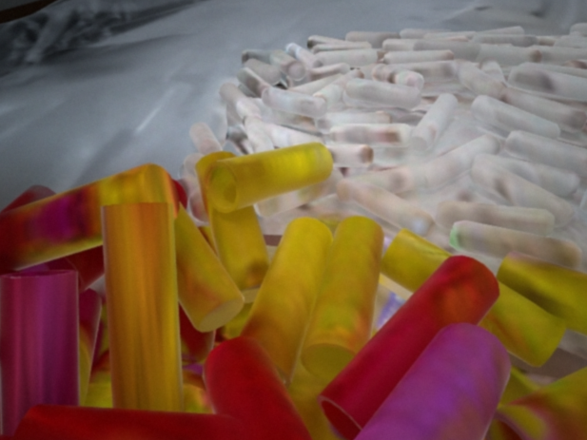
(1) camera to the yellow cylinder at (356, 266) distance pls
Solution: Approximately 11.1 centimeters.
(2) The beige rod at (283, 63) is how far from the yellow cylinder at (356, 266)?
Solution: Approximately 14.8 centimeters.
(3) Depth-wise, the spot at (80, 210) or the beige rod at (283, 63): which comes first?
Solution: The spot at (80, 210).
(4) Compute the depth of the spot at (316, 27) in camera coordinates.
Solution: Approximately 29.8 centimeters.
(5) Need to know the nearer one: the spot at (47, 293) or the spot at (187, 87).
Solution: The spot at (47, 293).
